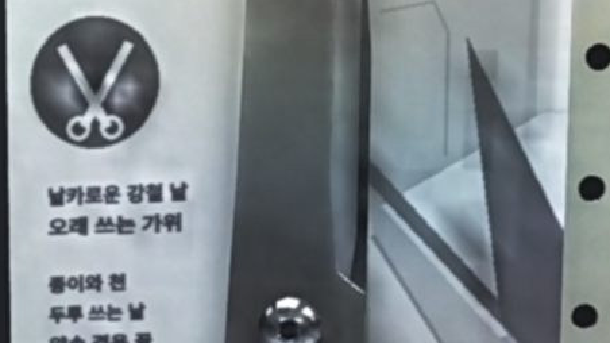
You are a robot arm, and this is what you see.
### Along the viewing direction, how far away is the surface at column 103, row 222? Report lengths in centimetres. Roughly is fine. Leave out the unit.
12

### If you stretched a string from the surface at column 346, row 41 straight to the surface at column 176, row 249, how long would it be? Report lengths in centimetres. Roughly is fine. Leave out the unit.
4

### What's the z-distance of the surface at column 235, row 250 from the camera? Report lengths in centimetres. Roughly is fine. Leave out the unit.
11

